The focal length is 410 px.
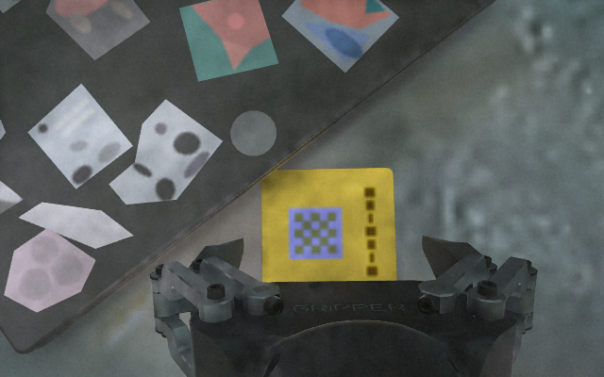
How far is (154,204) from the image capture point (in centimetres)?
23.2

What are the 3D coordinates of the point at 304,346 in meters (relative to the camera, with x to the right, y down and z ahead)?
(0.001, 0.034, 0.088)

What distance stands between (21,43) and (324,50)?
17.5 centimetres

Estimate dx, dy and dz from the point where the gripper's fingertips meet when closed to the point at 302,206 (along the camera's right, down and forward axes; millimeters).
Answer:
(-16, -15, 21)

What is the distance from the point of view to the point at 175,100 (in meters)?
0.236

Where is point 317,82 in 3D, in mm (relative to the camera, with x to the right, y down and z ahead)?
(9, -61, 236)

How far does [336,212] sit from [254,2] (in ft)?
0.437

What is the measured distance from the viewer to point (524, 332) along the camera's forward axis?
15.4 cm

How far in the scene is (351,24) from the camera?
0.784 ft

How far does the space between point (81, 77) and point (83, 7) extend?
4.2 cm

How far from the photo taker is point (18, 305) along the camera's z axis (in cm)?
22.8

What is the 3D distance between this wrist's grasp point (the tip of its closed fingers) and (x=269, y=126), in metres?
0.071

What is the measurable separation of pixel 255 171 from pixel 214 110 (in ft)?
0.137

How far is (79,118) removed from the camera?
23.6 centimetres

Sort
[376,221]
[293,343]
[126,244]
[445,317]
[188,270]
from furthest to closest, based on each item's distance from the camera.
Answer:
[376,221]
[126,244]
[188,270]
[445,317]
[293,343]

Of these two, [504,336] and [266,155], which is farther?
[266,155]

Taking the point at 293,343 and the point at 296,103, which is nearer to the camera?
the point at 293,343

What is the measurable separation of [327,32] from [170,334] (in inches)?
7.06

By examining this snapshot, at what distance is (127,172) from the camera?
23.3 centimetres

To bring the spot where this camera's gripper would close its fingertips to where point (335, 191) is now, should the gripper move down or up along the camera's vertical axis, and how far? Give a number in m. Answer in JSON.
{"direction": "up", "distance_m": 0.024}

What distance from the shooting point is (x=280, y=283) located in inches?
5.60

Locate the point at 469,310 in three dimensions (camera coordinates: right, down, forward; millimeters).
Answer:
(47, 35, 117)

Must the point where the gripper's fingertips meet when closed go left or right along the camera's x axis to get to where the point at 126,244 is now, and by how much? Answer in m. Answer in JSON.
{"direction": "left", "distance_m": 0.114}

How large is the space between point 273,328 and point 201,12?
19.6 centimetres

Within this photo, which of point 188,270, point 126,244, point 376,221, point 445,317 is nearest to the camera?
point 445,317

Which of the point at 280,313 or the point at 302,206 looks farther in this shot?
the point at 302,206

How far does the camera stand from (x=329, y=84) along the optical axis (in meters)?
0.236
